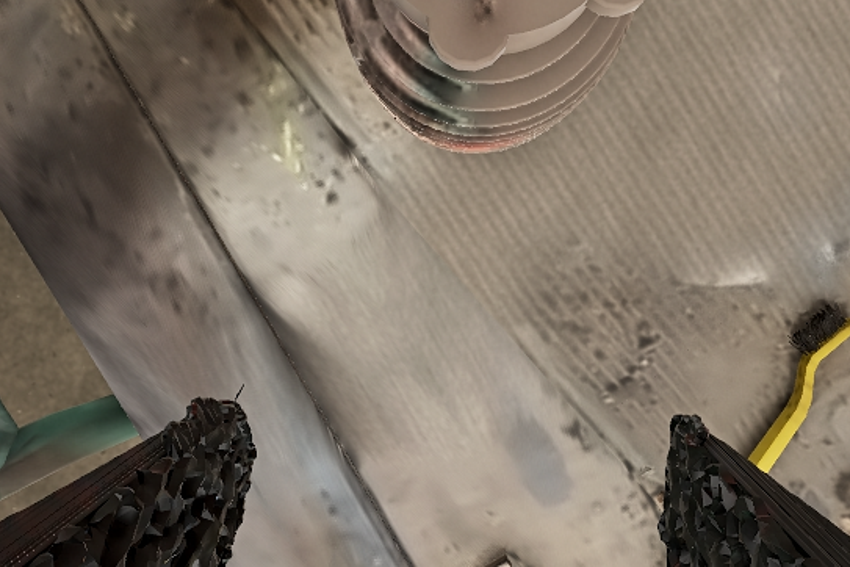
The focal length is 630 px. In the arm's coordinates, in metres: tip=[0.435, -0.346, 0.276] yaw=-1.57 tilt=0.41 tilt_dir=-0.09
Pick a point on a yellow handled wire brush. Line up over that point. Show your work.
Yellow handled wire brush: at (763, 453)
Going straight down, the gripper lands at: (455, 277)
Gap right in the picture ~ 0.162 m
Gap up in the picture ~ -0.083 m
Picture right, in the arm's axes = (cos(yaw), sin(yaw)) = (cos(-1.57), sin(-1.57)) = (0.001, -1.000)
Picture up, in the arm's axes = (-sin(yaw), cos(yaw)) = (1.000, 0.001)
Move = gap right * picture right + gap up * picture up = 0.162 * (0.001, -1.000) + (-0.083) * (1.000, 0.001) = (-0.083, -0.162) m
Goal = tip + move = (0.435, -0.346) + (-0.083, -0.162) = (0.352, -0.508) m
Length of the move = sqrt((-0.083)**2 + (-0.162)**2) = 0.182 m
Lined up before moving (within 0.02 m)? 0.182 >= 0.02, so no
